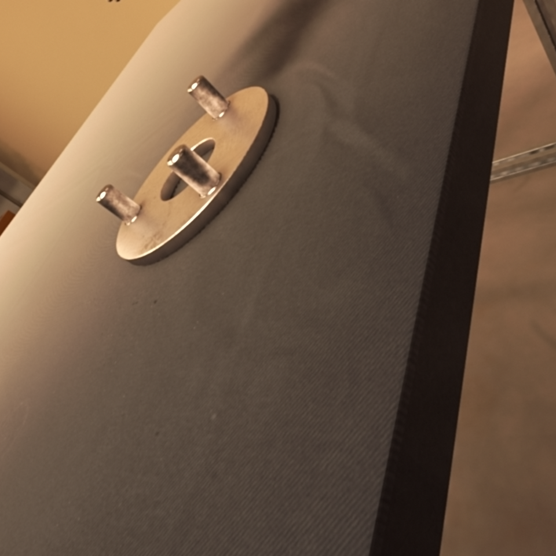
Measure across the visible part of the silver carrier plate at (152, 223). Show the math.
Physical size ~ 13.7 cm
Opposite edges: (117, 251), (255, 86)
Size in pixels = sqrt((255 - 117)**2 + (251 - 86)**2) = 215 px
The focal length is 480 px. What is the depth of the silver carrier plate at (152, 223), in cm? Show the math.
Distance from the camera = focal length * physical size / size in pixels = 480 * 13.7 / 215 = 30.6 cm
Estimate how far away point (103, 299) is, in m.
0.30
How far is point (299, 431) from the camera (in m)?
0.13
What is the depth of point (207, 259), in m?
0.23
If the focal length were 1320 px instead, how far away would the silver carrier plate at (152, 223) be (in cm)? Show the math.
Distance from the camera = focal length * physical size / size in pixels = 1320 * 13.7 / 215 = 84.1 cm
